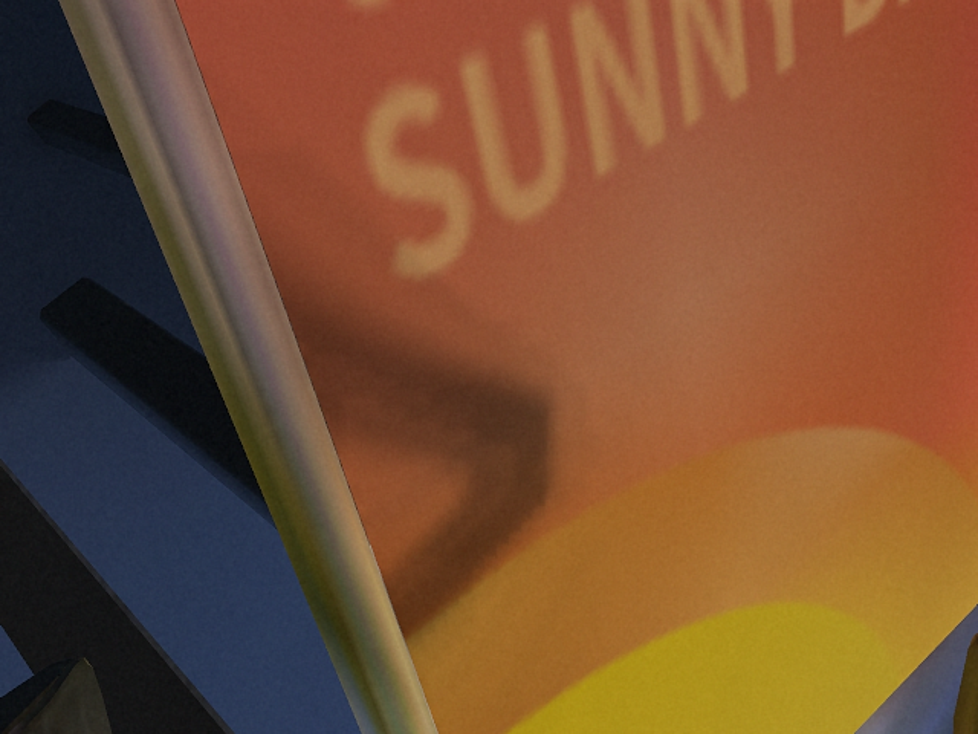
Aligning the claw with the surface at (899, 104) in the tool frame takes 5.2 cm to the right and 3.4 cm up.
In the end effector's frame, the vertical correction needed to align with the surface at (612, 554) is 1.4 cm down.
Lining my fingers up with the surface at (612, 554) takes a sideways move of 1.3 cm to the right.
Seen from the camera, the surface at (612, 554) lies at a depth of 14.2 cm.
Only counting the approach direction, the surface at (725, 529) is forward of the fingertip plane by 5.5 cm.
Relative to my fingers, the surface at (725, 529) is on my right.
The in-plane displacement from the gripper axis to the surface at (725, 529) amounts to 3.0 cm to the right and 2.0 cm down.
